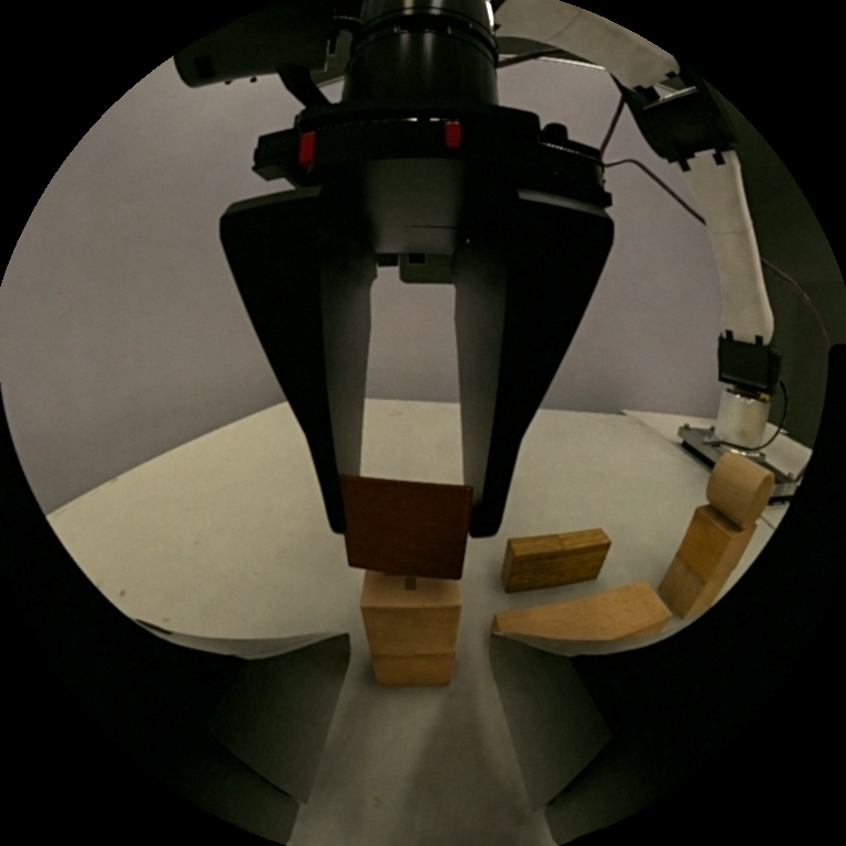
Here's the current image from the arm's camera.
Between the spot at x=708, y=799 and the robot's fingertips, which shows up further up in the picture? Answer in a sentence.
The robot's fingertips are further up in the picture.
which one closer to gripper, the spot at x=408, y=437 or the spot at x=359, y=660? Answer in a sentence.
Comparing the spot at x=408, y=437 with the spot at x=359, y=660, the fingertips are nearer to the spot at x=359, y=660.
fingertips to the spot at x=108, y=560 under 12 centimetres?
no
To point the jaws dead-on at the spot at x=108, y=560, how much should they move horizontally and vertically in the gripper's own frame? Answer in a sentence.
To line the gripper up with the spot at x=108, y=560 in its own frame, it should move 23.0 centimetres left and 3.7 centimetres down.
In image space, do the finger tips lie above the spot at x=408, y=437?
No.
